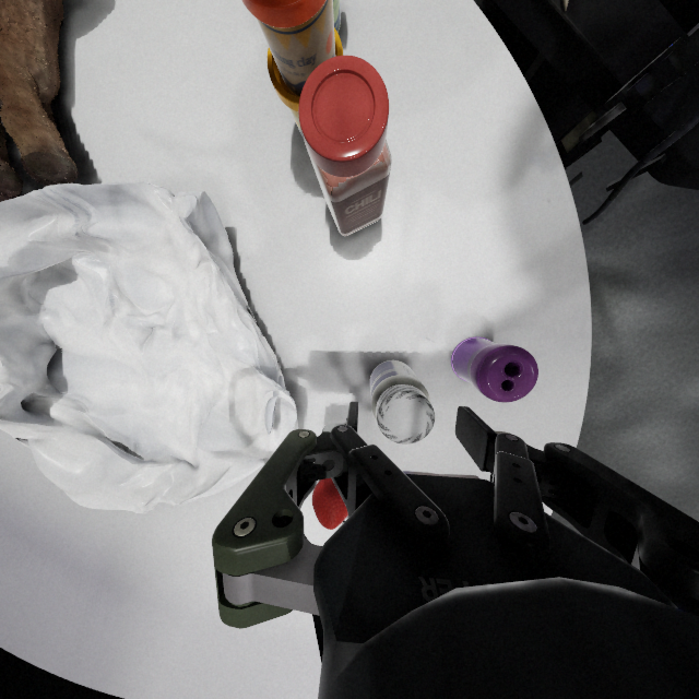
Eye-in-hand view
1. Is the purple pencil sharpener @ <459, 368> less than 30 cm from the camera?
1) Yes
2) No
1) Yes
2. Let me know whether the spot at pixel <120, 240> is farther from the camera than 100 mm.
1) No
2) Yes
2) Yes
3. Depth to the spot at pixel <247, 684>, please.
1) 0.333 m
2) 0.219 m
1) 0.333 m
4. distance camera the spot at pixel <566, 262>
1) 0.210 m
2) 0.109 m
1) 0.210 m
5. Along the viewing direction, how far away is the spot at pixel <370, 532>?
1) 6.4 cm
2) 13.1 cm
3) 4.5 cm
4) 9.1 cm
1) 6.4 cm
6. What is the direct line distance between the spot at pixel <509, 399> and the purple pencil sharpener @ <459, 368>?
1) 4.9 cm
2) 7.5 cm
1) 4.9 cm
